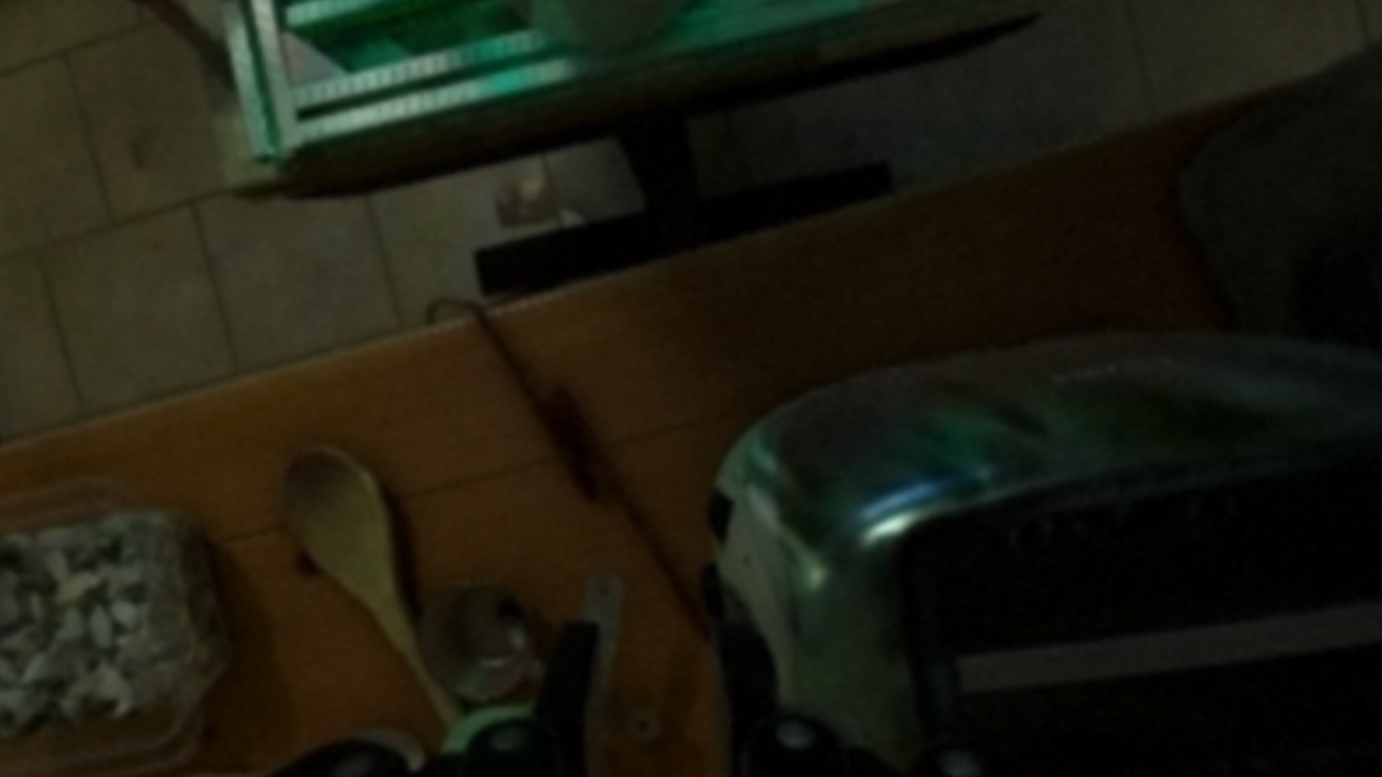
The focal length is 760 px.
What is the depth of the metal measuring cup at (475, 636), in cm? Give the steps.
True size ≈ 6.1 cm
Opposite edges: (461, 581), (491, 695)
Size in the image = √((491 − 461)² + (695 − 581)²) = 118 px
Distance = focal length × true size / size in the image = 760 × 6.1 / 118 = 39.3 cm
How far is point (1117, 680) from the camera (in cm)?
28.8
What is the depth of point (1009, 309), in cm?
37.3
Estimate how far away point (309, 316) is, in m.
1.32
